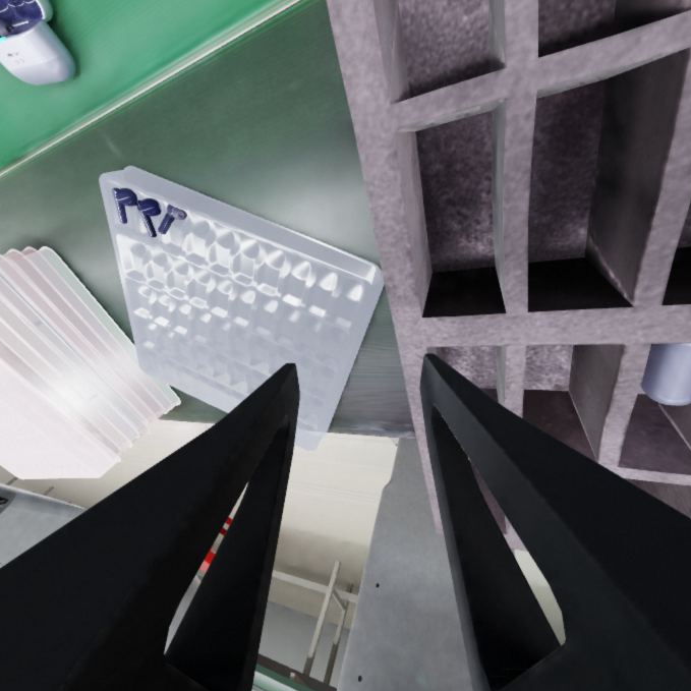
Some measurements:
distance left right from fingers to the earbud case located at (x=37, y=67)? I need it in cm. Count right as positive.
-24.2
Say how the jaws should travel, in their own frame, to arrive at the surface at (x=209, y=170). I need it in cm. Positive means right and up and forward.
[-12.3, +3.6, +19.9]
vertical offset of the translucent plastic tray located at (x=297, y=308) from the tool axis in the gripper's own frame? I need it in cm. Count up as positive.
-6.8
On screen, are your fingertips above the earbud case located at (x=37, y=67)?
no
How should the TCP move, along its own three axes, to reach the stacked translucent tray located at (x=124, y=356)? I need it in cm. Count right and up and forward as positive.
[-30.6, -18.8, +23.0]
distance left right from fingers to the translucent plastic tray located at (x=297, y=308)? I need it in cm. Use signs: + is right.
-5.3
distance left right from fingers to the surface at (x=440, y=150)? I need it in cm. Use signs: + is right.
+4.8
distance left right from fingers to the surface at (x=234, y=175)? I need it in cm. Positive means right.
-10.0
